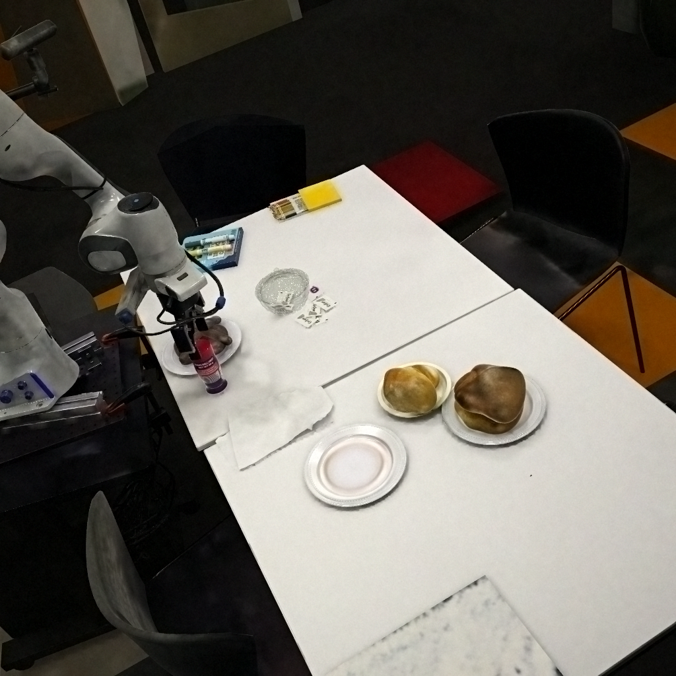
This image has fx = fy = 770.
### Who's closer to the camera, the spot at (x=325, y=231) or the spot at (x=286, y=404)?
spot at (x=286, y=404)

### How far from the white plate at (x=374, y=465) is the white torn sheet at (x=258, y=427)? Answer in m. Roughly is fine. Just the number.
0.3

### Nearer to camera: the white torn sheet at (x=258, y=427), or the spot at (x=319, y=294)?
white torn sheet at (x=258, y=427)

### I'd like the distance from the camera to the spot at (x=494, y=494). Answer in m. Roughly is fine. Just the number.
1.3

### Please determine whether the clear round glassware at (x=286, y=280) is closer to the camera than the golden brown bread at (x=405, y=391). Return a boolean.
false

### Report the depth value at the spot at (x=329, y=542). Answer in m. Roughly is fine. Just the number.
1.3

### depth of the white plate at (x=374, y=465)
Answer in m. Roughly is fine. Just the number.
1.4

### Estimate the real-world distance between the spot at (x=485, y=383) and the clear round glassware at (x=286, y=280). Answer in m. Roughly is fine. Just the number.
0.6

